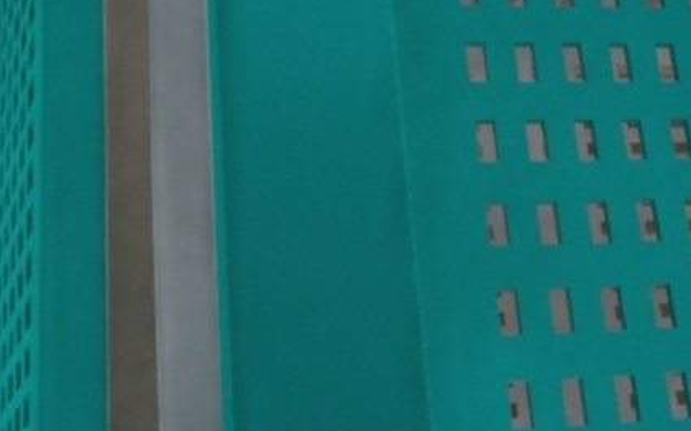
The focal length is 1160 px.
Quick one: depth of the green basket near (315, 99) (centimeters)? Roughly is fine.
About 8 cm
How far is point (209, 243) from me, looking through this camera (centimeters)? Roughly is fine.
About 25 cm
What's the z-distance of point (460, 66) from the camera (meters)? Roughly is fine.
About 0.20 m
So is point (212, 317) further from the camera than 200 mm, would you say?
Yes
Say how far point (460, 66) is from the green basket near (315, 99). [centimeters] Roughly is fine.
About 12 cm
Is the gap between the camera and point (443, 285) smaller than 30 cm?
Yes
